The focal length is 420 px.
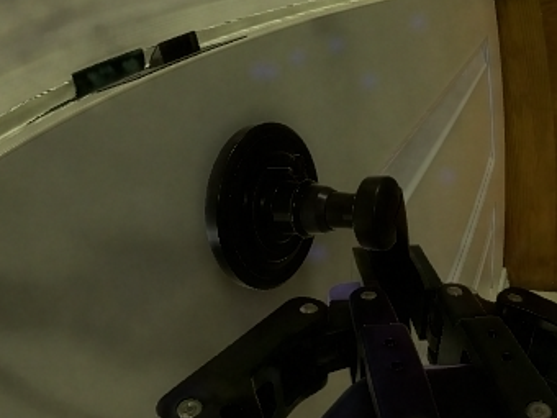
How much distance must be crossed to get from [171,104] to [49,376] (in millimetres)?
86

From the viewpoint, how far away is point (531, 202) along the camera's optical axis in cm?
97.0

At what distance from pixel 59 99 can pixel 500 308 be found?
0.575ft

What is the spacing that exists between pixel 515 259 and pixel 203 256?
1186mm

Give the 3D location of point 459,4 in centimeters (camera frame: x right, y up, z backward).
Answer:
(21.8, 26.1, -45.0)

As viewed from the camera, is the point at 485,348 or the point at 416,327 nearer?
the point at 485,348

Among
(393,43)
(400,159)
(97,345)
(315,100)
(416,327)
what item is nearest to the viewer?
(97,345)

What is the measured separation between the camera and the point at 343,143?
21.7 cm

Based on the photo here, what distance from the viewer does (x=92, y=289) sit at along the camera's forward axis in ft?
0.347

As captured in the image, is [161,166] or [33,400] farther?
[161,166]

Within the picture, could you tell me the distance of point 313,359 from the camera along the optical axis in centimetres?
11.7

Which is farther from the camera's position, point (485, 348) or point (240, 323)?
point (240, 323)

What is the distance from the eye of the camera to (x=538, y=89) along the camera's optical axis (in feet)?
2.701

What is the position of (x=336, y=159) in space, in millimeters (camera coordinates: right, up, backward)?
(29, 25, -212)

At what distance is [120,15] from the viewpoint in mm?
158

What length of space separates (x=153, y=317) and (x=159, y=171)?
4.4 centimetres

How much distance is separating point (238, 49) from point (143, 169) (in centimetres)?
5.9

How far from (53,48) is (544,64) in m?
0.981

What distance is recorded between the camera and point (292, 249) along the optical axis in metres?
0.168

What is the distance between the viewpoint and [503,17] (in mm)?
787

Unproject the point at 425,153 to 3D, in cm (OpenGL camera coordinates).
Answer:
(12.9, 5.1, -35.5)

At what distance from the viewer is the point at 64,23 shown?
0.140 m

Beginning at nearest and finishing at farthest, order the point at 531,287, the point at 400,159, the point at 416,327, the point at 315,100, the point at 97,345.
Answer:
the point at 97,345 < the point at 416,327 < the point at 315,100 < the point at 400,159 < the point at 531,287
